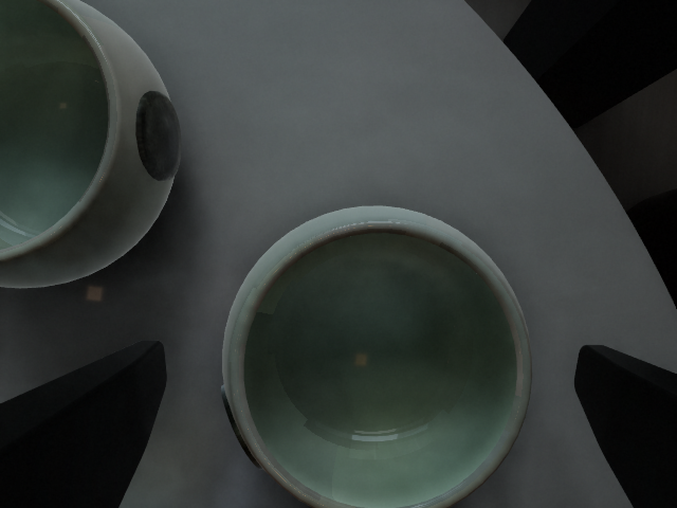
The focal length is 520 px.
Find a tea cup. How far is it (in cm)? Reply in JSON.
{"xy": [371, 342], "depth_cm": 13.6}
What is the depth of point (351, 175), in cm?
14.1
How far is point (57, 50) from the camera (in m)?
0.131
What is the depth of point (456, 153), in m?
0.141
